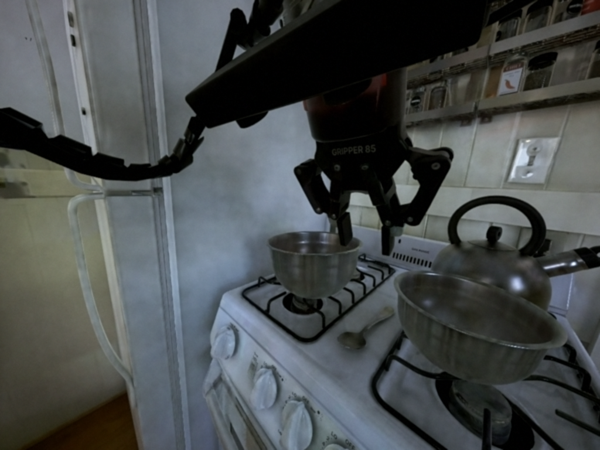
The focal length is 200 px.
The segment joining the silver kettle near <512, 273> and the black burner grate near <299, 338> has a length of thirty-nine centimetres.
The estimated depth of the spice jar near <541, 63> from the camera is forty-five centimetres.
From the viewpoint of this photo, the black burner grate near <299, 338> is thirty-five centimetres away.
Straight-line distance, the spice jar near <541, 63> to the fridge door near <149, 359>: one hundred fourteen centimetres.
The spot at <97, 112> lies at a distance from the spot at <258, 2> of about forty-one centimetres.
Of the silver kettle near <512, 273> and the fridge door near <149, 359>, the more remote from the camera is the fridge door.
